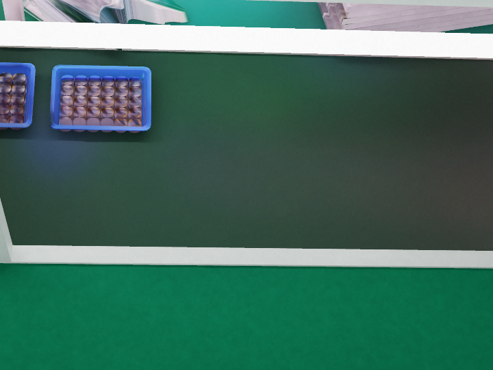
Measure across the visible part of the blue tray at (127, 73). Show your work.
Physical size ≈ 22.8 cm
Edges: (50, 96), (151, 99)
Size in the image = √((151 − 50)² + (99 − 96)²) = 101 px
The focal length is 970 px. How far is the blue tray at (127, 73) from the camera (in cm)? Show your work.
Depth = focal length × physical size / size in the image = 970 × 22.8 / 101 = 219.0 cm
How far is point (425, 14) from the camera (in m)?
2.249
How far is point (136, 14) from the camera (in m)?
2.284
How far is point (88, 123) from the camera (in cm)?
218.2
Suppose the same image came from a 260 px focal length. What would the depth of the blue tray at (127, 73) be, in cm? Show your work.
Depth = focal length × physical size / size in the image = 260 × 22.8 / 101 = 58.7 cm
